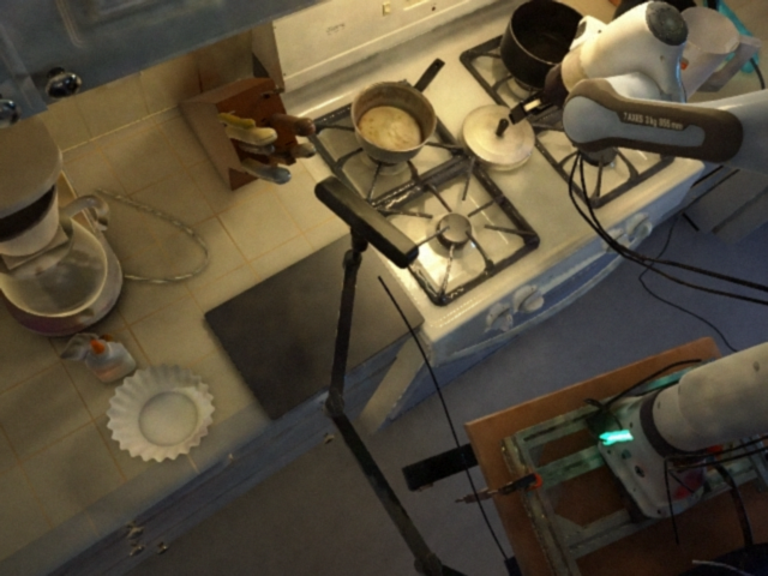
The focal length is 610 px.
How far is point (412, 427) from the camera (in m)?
1.932
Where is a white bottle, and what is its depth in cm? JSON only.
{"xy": [108, 354], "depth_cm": 86.5}
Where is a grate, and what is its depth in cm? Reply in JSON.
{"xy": [467, 58], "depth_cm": 134.6}
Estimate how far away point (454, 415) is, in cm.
197.0
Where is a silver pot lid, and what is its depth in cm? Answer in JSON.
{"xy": [503, 153], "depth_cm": 122.5}
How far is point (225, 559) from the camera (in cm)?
170.4
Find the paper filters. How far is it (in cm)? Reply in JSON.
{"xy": [159, 413], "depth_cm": 95.1}
